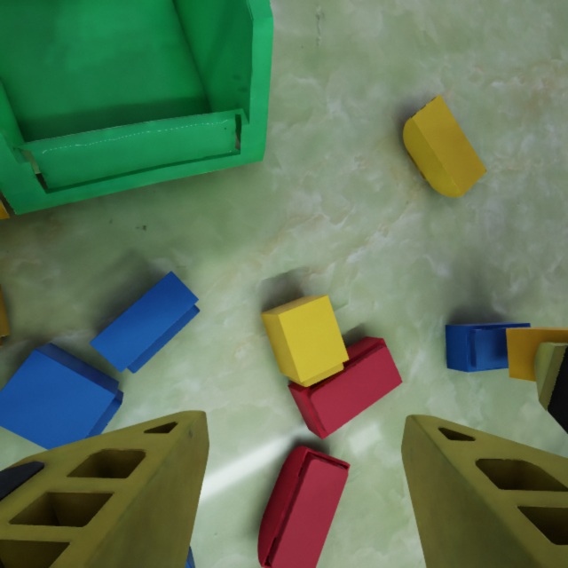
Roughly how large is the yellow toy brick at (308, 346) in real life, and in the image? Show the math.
Actual size ≈ 4.9 cm
Edge pixels: (292, 300), (320, 380)
Size in pixels = √((320 − 292)² + (380 − 300)²) = 85 px
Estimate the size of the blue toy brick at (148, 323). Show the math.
Actual size ≈ 4.7 cm
Edge pixels: (109, 361), (187, 287)
Size in pixels = √((187 − 109)² + (361 − 287)²) = 108 px
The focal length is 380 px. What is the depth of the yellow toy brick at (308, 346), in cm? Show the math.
Distance from the camera = focal length × actual size / size in pixels = 380 × 4.9 / 85 = 21.9 cm
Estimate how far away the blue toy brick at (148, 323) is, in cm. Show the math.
Distance from the camera = focal length × actual size / size in pixels = 380 × 4.7 / 108 = 16.5 cm
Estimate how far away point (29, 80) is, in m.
0.19
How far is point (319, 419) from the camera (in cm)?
21.2
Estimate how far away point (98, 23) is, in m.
0.20
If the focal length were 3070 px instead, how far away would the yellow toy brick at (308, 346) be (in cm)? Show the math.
Distance from the camera = focal length × actual size / size in pixels = 3070 × 4.9 / 85 = 177.0 cm
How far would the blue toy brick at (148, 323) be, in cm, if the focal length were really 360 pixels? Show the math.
Distance from the camera = focal length × actual size / size in pixels = 360 × 4.7 / 108 = 15.7 cm
